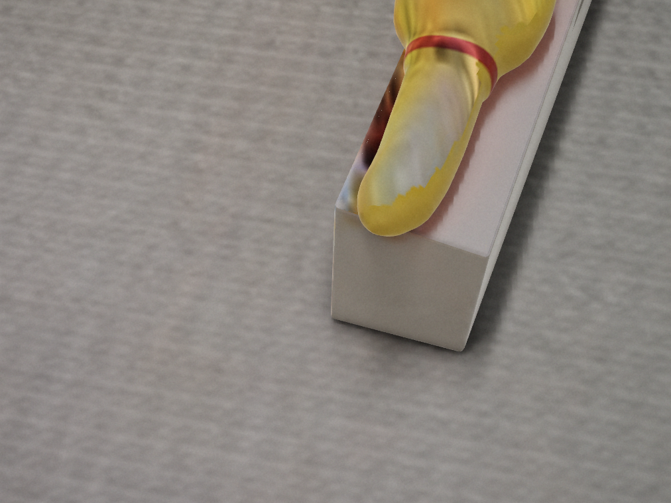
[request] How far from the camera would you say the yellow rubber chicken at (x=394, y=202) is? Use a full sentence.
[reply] As far as I can tell, the yellow rubber chicken at (x=394, y=202) is 34.7 centimeters from the camera.
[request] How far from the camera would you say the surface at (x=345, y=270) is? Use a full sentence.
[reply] As far as I can tell, the surface at (x=345, y=270) is 38.2 centimeters from the camera.
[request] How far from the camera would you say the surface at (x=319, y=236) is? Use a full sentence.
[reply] As far as I can tell, the surface at (x=319, y=236) is 41.8 centimeters from the camera.
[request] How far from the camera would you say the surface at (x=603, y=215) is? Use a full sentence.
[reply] As far as I can tell, the surface at (x=603, y=215) is 41.6 centimeters from the camera.
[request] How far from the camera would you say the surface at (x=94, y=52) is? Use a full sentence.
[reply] As far as I can tell, the surface at (x=94, y=52) is 47.2 centimeters from the camera.
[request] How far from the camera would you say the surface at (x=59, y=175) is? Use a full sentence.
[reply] As far as I can tell, the surface at (x=59, y=175) is 43.9 centimeters from the camera.
